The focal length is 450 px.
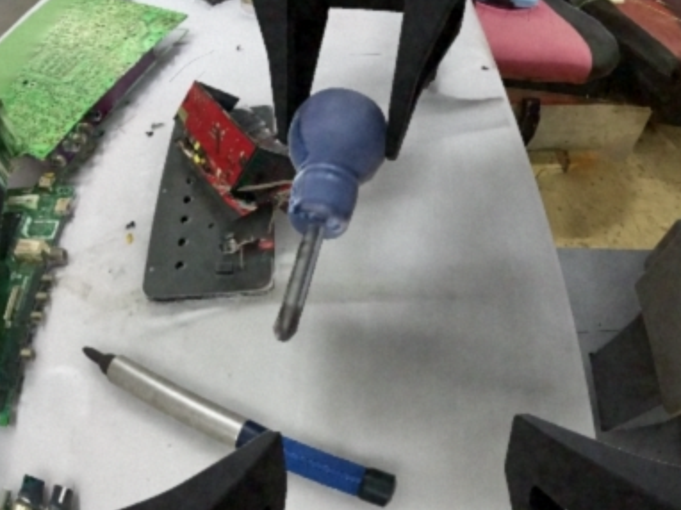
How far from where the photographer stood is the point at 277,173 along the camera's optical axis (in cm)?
27.1

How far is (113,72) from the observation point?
0.34m

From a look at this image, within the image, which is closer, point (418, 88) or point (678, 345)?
point (418, 88)

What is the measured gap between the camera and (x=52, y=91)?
12.24 inches

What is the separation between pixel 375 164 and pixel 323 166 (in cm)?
2.2

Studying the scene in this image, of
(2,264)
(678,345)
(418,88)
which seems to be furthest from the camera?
(678,345)

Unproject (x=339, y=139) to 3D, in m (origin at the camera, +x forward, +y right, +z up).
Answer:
(0.145, -0.001, 0.038)

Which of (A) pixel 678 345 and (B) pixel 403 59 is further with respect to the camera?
(A) pixel 678 345

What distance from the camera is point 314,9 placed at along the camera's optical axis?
169mm

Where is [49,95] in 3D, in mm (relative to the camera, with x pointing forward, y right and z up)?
(308, -251, 131)

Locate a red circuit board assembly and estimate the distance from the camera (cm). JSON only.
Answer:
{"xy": [261, 168], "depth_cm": 25.9}

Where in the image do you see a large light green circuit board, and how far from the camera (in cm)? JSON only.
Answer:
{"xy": [52, 104], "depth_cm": 30.4}

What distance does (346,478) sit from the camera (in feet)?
0.61

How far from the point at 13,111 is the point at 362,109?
0.32 metres

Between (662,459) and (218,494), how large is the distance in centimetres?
68.2

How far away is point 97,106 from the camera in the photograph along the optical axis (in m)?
0.35

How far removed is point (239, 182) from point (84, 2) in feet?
1.17

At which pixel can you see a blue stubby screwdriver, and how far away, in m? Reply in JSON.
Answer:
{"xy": [325, 184], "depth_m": 0.140}

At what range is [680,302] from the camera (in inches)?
13.75

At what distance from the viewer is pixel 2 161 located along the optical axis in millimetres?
247
